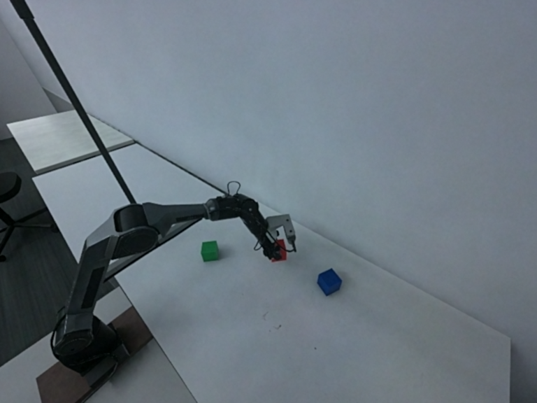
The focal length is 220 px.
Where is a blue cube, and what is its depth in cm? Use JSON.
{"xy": [327, 283], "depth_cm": 63.8}
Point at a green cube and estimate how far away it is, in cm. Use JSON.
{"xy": [212, 250], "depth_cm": 74.4}
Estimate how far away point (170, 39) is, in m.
0.870
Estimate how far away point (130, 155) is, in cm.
144.2
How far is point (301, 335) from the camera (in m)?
0.577
